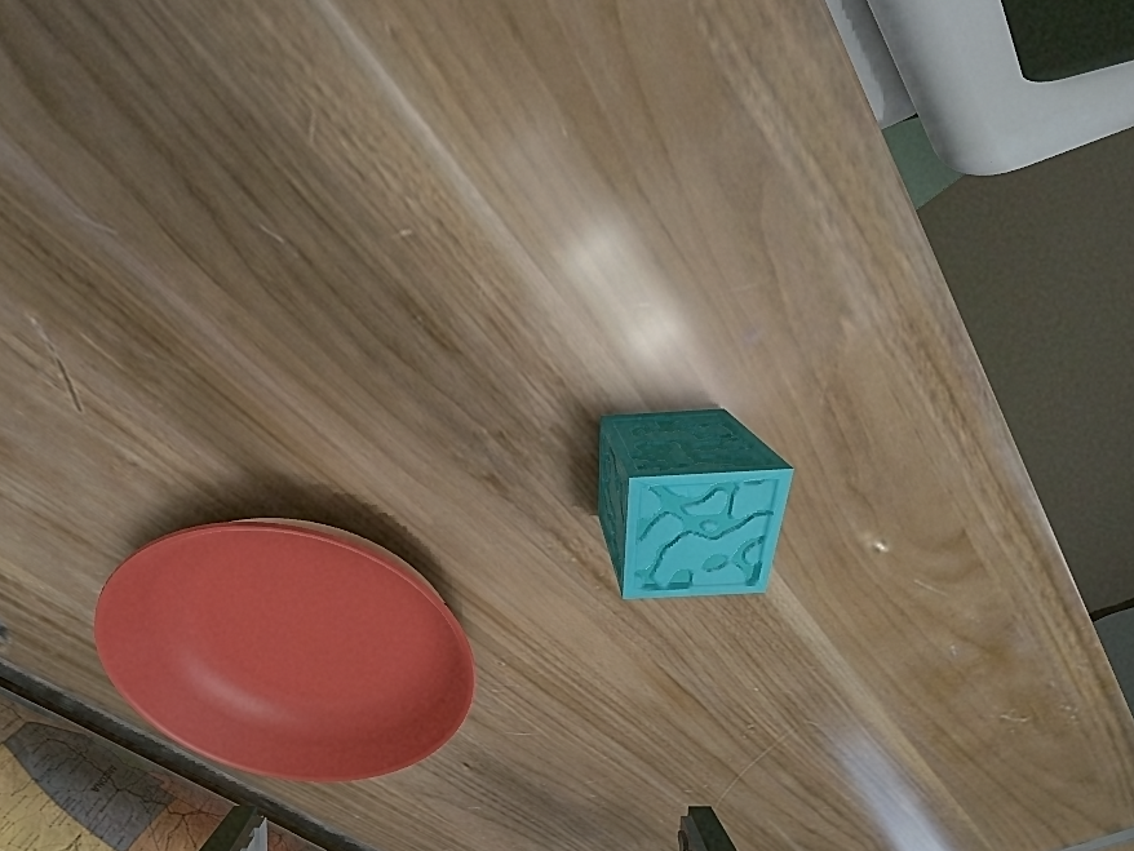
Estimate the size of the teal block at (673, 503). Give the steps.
Actual size ≈ 7.3 cm
Edges: (598, 507), (786, 498)
Size in pixels = √((786 - 598)² + (507 - 498)²) = 188 px
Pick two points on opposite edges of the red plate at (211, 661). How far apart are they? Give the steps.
Actual size ≈ 17.0 cm
Edges: (94, 621), (476, 676)
Size in pixels = √((476 - 94)² + (676 - 621)²) = 386 px
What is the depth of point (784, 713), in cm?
26.6
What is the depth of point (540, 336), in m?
0.17
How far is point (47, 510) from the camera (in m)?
0.21
